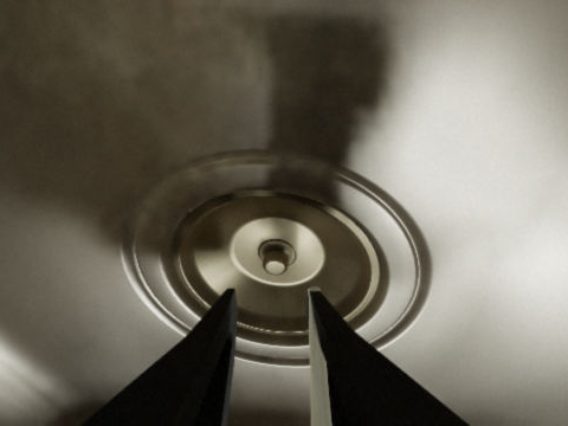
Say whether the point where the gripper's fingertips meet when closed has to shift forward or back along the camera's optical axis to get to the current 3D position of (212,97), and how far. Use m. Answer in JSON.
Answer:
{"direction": "back", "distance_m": 0.043}

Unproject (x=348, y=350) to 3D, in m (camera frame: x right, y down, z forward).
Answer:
(0.015, 0.032, 0.066)

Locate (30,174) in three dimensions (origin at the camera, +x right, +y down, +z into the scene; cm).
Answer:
(-7.7, -1.2, 8.5)

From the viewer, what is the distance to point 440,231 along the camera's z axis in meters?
0.084

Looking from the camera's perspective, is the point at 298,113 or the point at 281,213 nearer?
the point at 298,113

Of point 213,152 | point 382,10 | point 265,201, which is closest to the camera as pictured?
point 382,10

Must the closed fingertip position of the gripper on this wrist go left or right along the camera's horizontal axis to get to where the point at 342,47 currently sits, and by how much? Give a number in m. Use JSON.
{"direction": "right", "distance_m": 0.016}

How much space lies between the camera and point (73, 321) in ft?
0.420

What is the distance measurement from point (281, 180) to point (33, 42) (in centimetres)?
6.4

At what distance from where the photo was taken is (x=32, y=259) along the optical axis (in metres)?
0.106

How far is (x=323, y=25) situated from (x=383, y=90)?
0.018 metres

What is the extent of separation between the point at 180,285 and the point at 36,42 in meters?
0.094

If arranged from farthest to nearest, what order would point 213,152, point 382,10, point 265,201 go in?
point 265,201, point 213,152, point 382,10

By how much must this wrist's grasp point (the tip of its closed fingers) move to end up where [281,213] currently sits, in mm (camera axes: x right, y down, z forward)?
(4, -33, 1)

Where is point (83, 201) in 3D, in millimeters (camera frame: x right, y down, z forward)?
(-65, -4, 91)

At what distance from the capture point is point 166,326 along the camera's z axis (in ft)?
0.432

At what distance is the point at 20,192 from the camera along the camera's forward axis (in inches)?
3.49

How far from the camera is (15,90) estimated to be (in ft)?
0.226

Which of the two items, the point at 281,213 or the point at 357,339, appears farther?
the point at 281,213

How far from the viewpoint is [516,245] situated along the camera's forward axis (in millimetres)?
81

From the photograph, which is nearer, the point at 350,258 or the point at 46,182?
the point at 46,182

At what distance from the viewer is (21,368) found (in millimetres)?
146

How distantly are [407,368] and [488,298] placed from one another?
5.4cm

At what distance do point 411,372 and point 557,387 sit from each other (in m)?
0.053

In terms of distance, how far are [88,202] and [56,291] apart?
0.054m

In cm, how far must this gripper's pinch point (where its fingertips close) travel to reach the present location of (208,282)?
3.7

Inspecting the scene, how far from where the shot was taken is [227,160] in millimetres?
81
